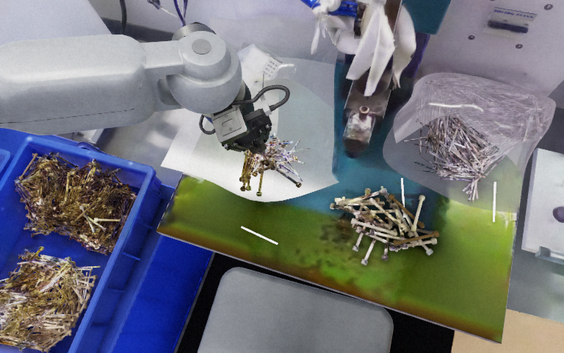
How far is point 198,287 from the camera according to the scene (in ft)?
5.005

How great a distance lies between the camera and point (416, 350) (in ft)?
4.519

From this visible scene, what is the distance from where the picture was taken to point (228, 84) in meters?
0.462

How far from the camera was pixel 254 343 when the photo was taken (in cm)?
119.5

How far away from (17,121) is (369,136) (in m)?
0.492

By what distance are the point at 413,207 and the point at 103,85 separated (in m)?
0.561

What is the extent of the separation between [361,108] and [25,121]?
1.508 feet

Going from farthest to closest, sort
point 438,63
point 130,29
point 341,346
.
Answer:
1. point 130,29
2. point 341,346
3. point 438,63

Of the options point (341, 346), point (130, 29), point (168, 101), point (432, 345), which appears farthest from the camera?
point (130, 29)

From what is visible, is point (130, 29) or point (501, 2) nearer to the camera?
point (501, 2)

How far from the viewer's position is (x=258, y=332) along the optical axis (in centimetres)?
120.6

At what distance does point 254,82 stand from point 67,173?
0.655m

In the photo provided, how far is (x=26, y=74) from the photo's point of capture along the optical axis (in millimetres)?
396

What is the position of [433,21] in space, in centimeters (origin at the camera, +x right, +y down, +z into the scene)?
(18.0, -18.3, 46.1)

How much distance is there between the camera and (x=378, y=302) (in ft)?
2.215

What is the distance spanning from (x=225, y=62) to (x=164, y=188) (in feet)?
2.566

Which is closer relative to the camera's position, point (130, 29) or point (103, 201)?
point (103, 201)

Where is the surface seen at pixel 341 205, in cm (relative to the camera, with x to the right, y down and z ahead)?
(11.1, 5.5, 73.2)

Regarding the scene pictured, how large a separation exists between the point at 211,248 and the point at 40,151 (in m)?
0.712

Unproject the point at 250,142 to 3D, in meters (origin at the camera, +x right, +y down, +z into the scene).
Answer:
(-0.056, -0.061, 0.699)

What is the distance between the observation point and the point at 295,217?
74.5 cm

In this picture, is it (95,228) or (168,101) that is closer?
(168,101)

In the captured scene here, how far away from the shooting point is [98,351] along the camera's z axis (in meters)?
1.007
